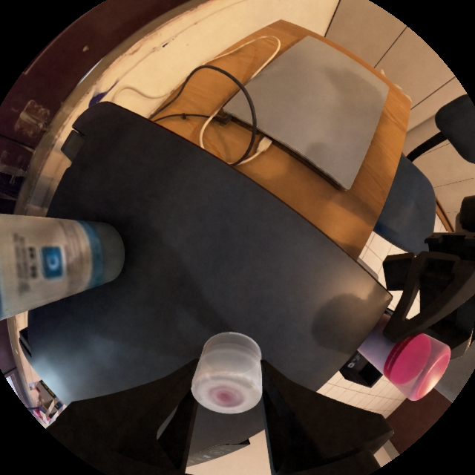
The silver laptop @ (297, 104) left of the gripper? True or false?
False.
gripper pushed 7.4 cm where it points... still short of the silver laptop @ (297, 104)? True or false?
True.
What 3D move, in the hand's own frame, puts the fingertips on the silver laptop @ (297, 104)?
Right 10.7 cm; up 29.6 cm; forward 16.8 cm.
